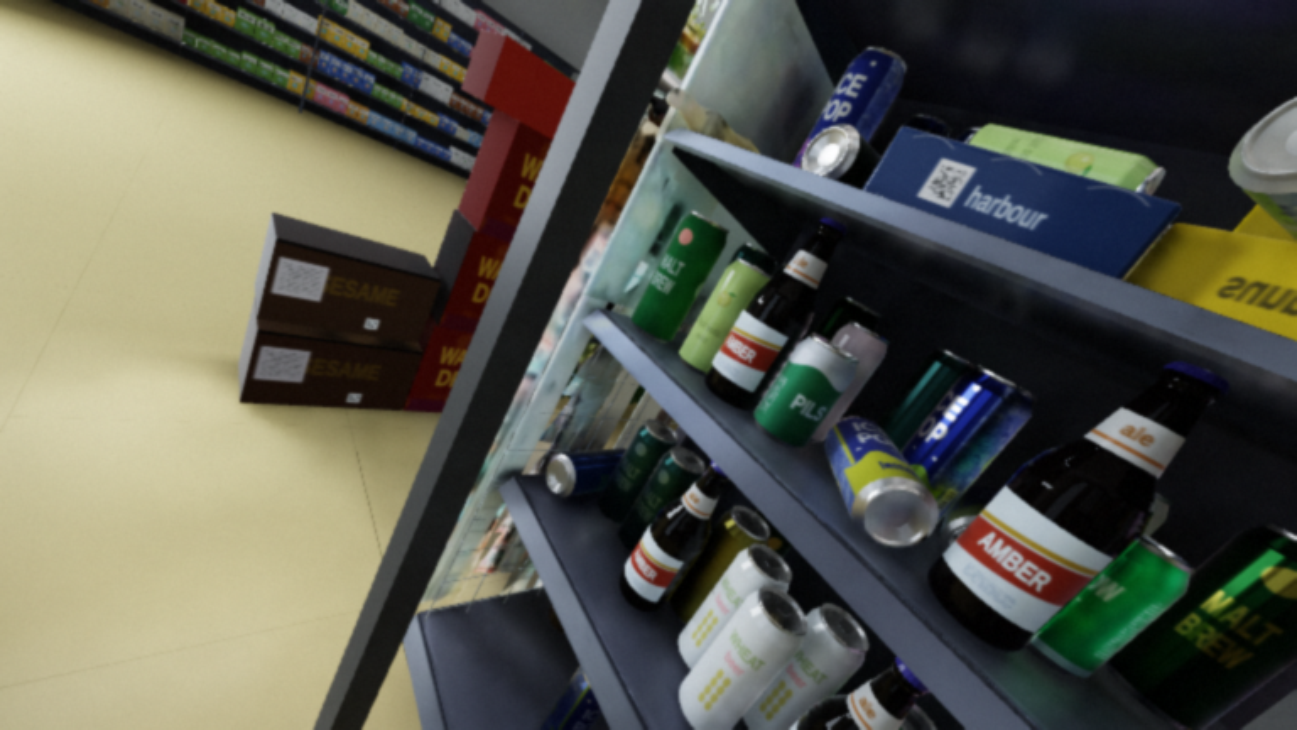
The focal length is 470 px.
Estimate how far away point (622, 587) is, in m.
0.612
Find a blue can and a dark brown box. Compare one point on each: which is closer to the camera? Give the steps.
Blue can: at (1000, 411), depth ≈ 42.3 cm
Dark brown box: at (303, 288), depth ≈ 125.4 cm
Compare the depths: 42.3 < 125.4
Answer: blue can
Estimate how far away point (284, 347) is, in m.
1.251
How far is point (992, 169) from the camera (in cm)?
37.2
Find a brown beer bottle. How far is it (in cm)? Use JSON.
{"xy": [990, 583], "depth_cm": 32.7}
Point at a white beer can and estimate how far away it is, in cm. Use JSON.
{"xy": [723, 671], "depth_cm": 47.8}
